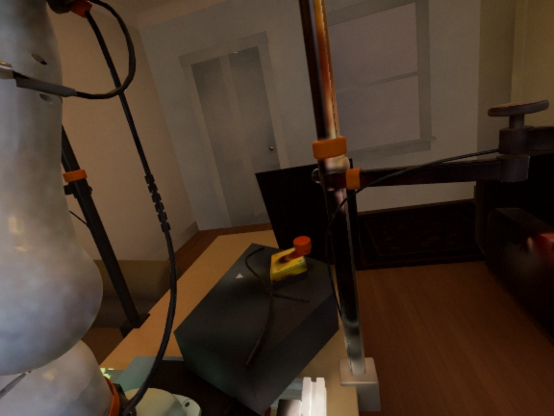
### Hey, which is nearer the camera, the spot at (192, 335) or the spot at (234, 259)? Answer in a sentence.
The spot at (192, 335) sits closer.

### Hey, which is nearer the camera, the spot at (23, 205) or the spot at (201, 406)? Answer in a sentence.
The spot at (23, 205) sits closer.

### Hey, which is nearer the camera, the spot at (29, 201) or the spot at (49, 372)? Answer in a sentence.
The spot at (29, 201) sits closer.

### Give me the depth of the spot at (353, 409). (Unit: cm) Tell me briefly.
Depth: 46.8 cm.

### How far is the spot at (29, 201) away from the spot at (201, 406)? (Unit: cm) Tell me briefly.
42.3 cm

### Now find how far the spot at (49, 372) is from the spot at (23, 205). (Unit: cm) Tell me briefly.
Somewhere around 17.5 cm.

